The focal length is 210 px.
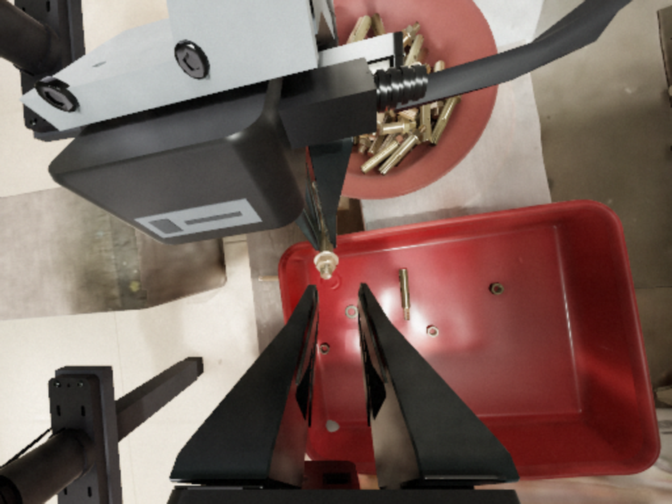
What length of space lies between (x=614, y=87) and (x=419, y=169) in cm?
37.4

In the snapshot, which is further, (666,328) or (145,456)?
(145,456)

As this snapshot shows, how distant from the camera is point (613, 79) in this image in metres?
0.30

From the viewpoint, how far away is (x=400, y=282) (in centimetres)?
23.8

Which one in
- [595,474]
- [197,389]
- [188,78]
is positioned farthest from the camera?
[197,389]

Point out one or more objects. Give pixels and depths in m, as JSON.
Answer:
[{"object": "brass anchor bolt", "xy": [381, 158], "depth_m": 0.227}, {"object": "loose bolt", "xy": [404, 293], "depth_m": 0.236}]

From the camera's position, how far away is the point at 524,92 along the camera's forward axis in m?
0.23

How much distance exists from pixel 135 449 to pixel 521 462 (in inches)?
31.55

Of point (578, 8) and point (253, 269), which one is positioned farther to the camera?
point (253, 269)

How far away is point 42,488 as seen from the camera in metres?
0.23

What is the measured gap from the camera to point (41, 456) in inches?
9.69

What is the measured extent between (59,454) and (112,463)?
0.216 ft

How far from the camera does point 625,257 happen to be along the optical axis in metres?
0.18

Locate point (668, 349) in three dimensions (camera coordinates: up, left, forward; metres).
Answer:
(-0.142, -0.482, 0.299)

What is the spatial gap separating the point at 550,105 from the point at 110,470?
0.83m

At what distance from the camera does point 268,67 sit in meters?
0.03

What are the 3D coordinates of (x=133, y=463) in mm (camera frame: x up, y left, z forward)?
(-530, 507, 516)

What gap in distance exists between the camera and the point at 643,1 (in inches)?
11.74
